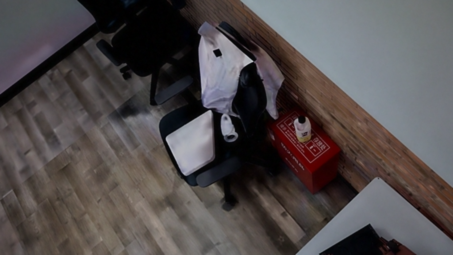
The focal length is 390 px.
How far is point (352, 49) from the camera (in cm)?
100.1
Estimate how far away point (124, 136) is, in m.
3.03
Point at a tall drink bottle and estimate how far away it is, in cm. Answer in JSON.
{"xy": [303, 135], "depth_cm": 205.0}
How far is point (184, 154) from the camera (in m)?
2.19
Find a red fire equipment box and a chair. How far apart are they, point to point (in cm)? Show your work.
Red fire equipment box: pixel (310, 170), depth ≈ 208.6 cm
Chair: pixel (159, 43), depth ≈ 271.5 cm
Offset across the image ≈ 121.1 cm
Depth offset = 271.5 - 208.6 = 62.9 cm
Distance = √(offset across the image² + depth offset²) = √(121.1² + 62.9²) = 136.5 cm
